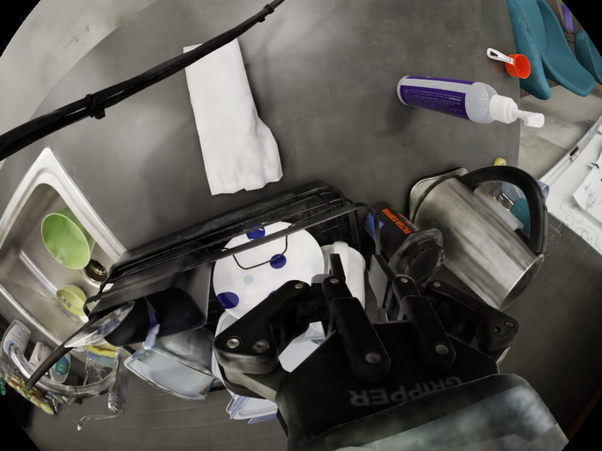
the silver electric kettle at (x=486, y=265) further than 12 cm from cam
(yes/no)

Yes

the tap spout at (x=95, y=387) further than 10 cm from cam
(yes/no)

Yes

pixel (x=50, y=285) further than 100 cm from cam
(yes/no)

No

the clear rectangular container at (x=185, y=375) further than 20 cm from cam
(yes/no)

Yes

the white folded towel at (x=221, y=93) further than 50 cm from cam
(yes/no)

No

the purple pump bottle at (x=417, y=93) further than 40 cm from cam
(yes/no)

No

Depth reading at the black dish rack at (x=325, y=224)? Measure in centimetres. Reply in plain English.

The distance between the lens and the black dish rack at (x=325, y=224) is 36.8 cm.

